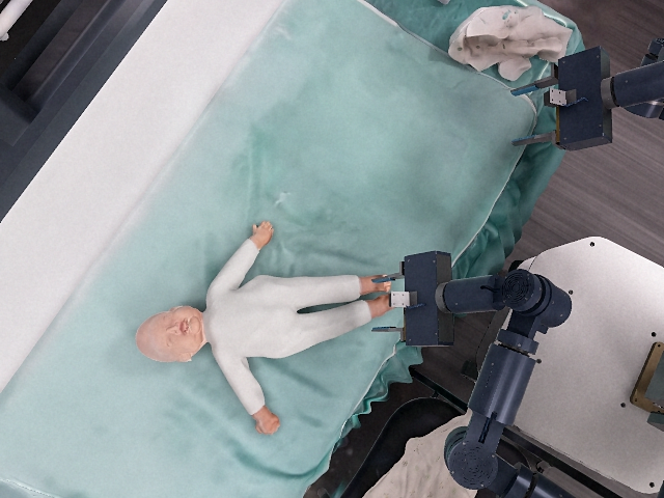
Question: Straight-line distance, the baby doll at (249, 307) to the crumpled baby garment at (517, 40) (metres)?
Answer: My estimate is 0.82 m.

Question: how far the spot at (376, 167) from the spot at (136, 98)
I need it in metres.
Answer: About 0.51 m.

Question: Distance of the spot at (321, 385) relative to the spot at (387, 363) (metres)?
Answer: Approximately 0.25 m.

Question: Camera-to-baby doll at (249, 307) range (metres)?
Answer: I'd say 1.17 m.

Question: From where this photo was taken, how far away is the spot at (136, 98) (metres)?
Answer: The spot at (136, 98) sits about 1.09 m away.

